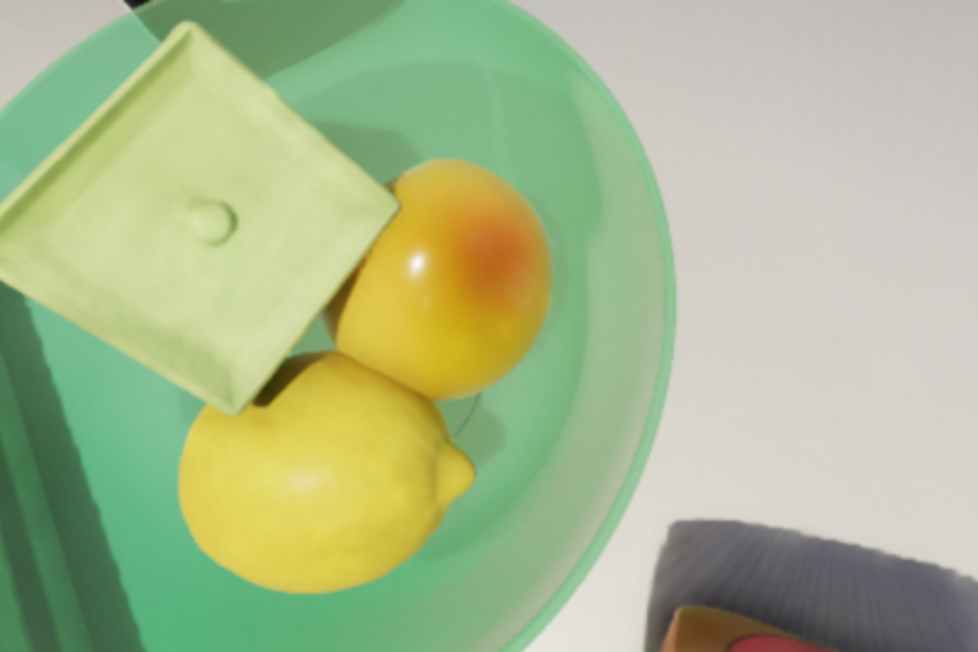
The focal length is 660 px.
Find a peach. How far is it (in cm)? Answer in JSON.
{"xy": [429, 322], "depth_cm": 14.0}
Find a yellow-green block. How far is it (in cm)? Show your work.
Pixel: (229, 210)
Edge pixels: (73, 133), (301, 335)
Apparent size = √((301 − 73)² + (335 − 133)²) = 305 px
Real size ≈ 5.3 cm
Distance from the camera = focal length × real size ÷ apparent size = 660 × 5.3 ÷ 305 = 11.5 cm
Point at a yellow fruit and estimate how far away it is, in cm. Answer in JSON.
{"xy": [361, 485], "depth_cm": 13.1}
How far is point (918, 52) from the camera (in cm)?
23.2
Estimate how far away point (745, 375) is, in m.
0.189
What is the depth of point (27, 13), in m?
0.266
